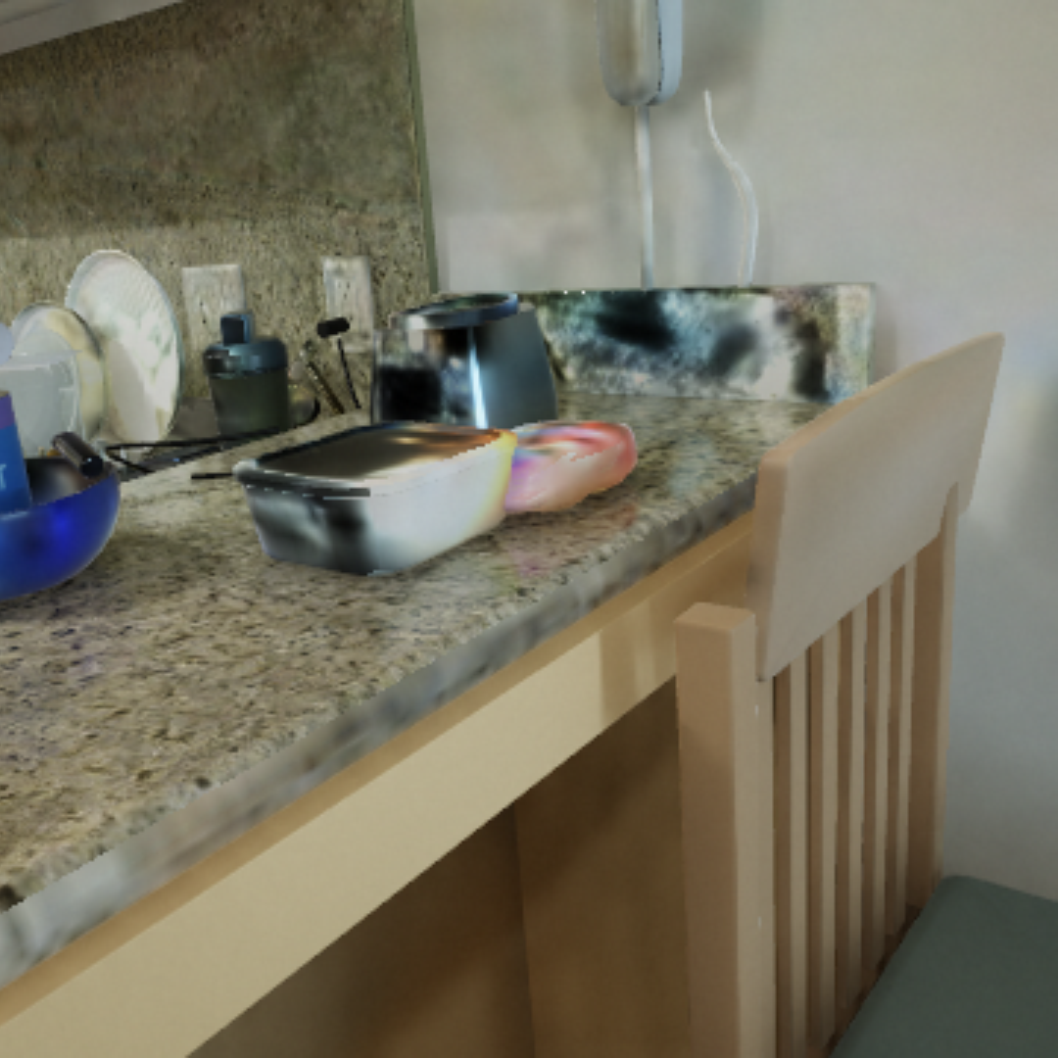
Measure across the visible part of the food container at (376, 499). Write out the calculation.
Real span ≈ 17.0 cm
Edges: (258, 533), (511, 461)
Apparent span = √((511 - 258)² + (533 - 461)²) = 263 px
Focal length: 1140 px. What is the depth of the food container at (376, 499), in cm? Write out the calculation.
Distance from the camera = focal length · real span / apparent span = 1140 · 17.0 / 263 = 73.7 cm
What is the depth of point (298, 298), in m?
1.416
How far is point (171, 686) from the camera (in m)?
0.572
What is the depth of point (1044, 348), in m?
0.908
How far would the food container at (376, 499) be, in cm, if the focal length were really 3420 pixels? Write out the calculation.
Distance from the camera = focal length · real span / apparent span = 3420 · 17.0 / 263 = 221.1 cm
